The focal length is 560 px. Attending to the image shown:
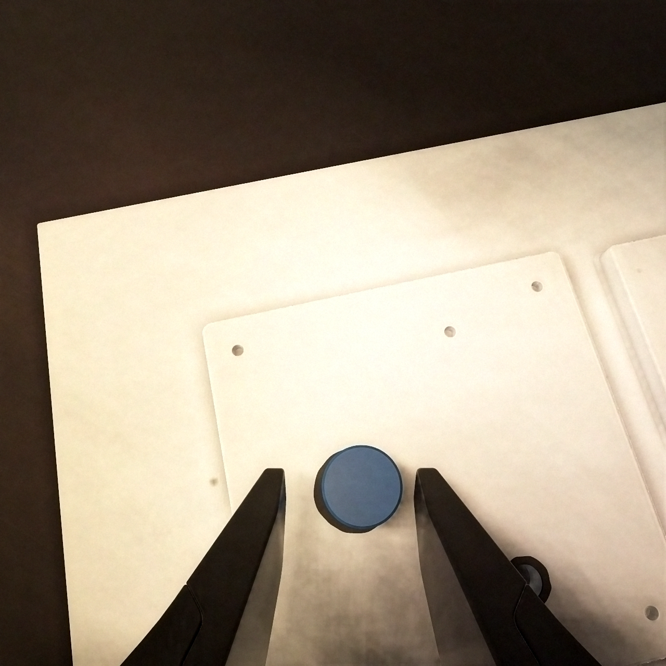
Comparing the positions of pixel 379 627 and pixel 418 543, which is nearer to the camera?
pixel 418 543

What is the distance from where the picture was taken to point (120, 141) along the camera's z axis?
0.645 feet

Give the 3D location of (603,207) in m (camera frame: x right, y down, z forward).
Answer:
(0.089, -0.041, 0.183)

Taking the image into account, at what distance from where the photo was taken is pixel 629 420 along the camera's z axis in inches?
6.42

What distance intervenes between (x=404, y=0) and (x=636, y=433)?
6.97 inches

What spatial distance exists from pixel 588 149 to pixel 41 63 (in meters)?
0.199

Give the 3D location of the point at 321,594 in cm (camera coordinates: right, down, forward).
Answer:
(-0.3, 6.6, 14.1)

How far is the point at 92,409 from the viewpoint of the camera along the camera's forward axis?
0.535 ft

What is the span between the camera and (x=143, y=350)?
0.168m

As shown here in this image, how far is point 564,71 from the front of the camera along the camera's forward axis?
206 millimetres

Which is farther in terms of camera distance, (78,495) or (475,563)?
(78,495)

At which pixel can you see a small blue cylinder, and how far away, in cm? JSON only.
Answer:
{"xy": [374, 491], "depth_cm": 11.0}

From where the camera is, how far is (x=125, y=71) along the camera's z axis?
20.5 centimetres

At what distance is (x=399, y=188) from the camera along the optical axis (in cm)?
18.4

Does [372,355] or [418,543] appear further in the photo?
[372,355]

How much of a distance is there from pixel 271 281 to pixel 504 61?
0.405 ft

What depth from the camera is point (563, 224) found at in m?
0.181

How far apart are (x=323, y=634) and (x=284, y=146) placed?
15.3 centimetres
